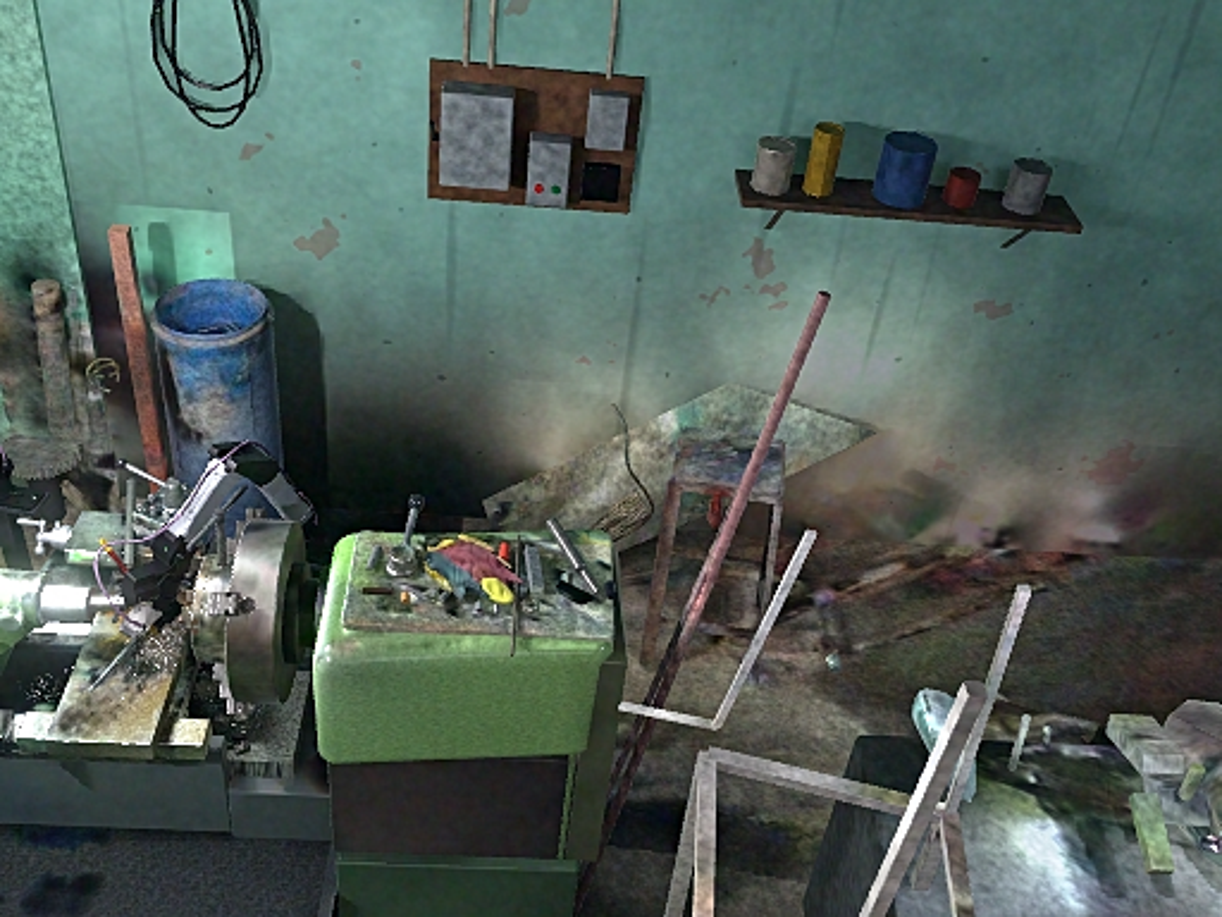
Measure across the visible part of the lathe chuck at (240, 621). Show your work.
Actual size ~ 43.5 cm
Opposite edges: (234, 713), (248, 508)
Size in pixels = sqrt((248 - 234)**2 + (713 - 508)**2) = 205 px
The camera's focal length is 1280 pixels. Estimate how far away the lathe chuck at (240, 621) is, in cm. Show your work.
Depth = focal length * actual size / size in pixels = 1280 * 43.5 / 205 = 271.6 cm
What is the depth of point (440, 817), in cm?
288.2
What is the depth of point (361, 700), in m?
2.573
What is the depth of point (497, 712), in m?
2.638
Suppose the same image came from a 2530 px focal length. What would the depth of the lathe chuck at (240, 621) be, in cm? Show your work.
Depth = focal length * actual size / size in pixels = 2530 * 43.5 / 205 = 536.9 cm
